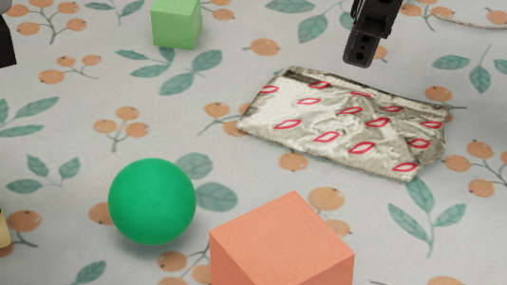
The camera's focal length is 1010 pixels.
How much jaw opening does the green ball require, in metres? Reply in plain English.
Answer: Looks like 0.062m.
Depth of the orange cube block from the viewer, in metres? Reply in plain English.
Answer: The depth is 0.636m.
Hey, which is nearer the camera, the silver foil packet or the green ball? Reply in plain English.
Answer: The green ball is closer to the camera.
